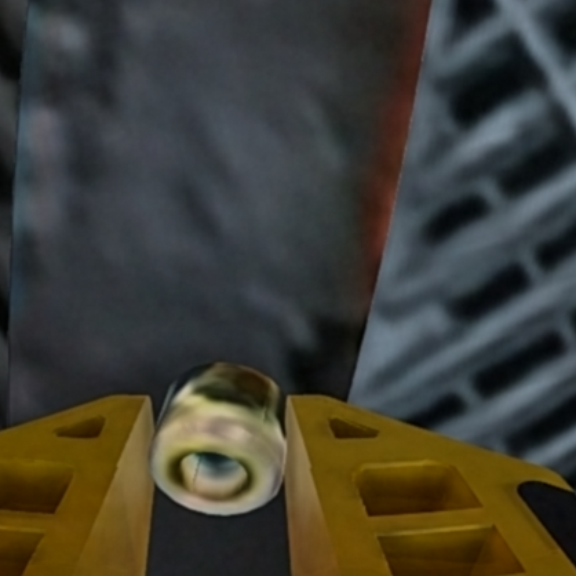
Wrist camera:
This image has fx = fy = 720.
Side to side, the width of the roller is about 1.7 centimetres.
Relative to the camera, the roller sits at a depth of 9.3 centimetres.
